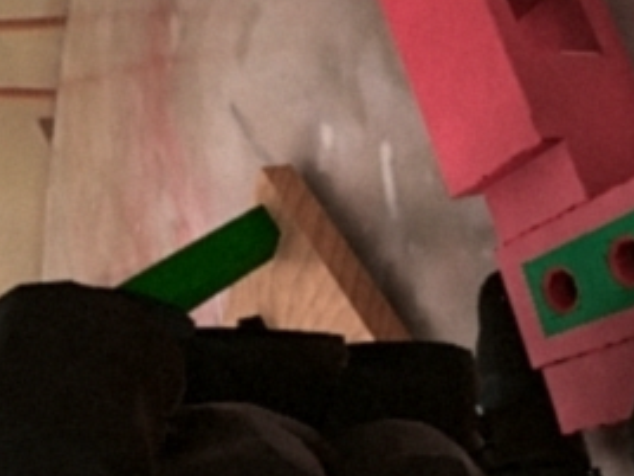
Comparing the point at column 247, row 394 with the headstock at column 540, row 29, the nearer to the camera is the point at column 247, row 394.
The estimated depth of the point at column 74, row 472 from the camera is 4.8 cm.
The point at column 112, row 233 appears at a camera distance of 40.9 cm.
In the comparison between the point at column 597, row 138 and the point at column 344, row 200, the closer to the camera is the point at column 597, row 138.
